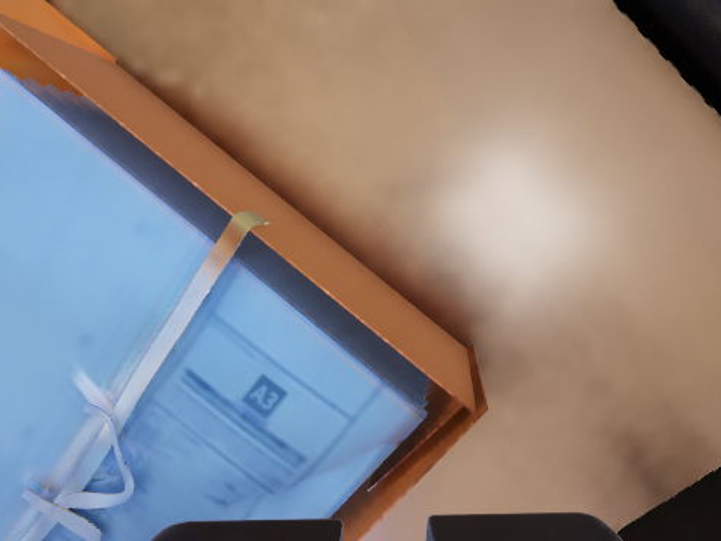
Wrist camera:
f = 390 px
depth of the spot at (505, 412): 0.182 m.
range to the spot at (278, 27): 0.179 m.
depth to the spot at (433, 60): 0.166 m.
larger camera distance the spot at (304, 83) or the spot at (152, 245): The spot at (304, 83).
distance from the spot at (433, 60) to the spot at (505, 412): 0.162 m.
